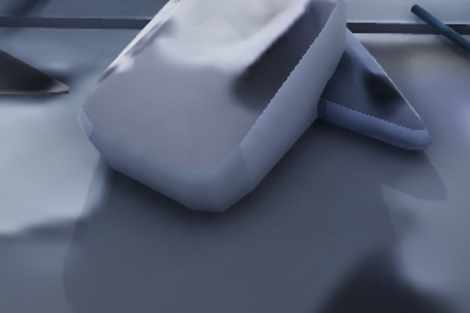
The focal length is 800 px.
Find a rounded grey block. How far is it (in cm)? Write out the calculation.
Pixel: (245, 61)
Edges: (156, 15), (297, 140)
Apparent size = √((297 − 156)² + (140 − 15)²) = 188 px
Actual size ≈ 7.4 cm
Distance from the camera = focal length × actual size ÷ apparent size = 800 × 7.4 ÷ 188 = 31.5 cm
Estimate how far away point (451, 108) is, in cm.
33.6
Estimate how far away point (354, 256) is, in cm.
28.1
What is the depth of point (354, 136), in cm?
32.4
